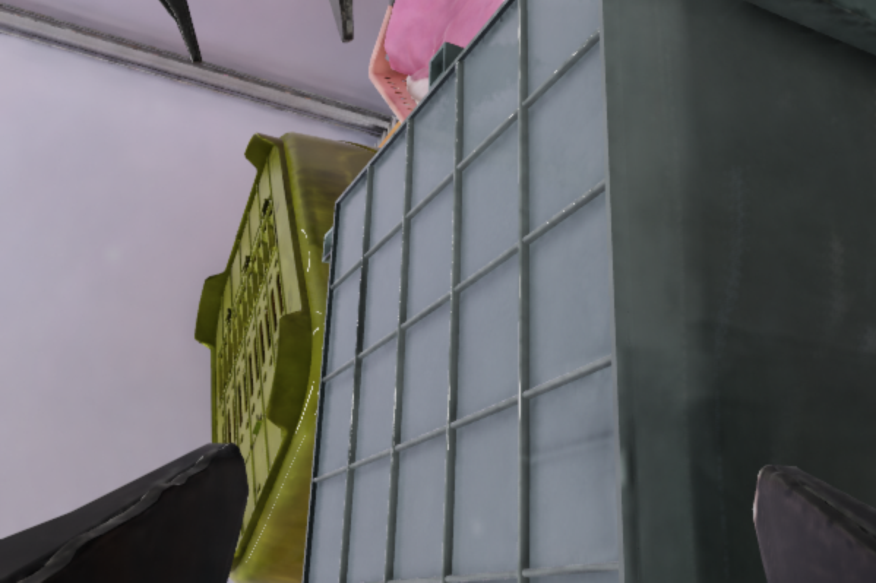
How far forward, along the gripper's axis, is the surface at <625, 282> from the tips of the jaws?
7.9 cm

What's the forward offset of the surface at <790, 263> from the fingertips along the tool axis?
9.9 cm

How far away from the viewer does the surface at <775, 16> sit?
27.6 cm

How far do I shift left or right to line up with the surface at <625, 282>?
Right: 3.4 cm

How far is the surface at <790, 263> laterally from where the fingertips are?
Right: 8.3 cm

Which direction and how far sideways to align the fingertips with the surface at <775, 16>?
Right: 8.9 cm

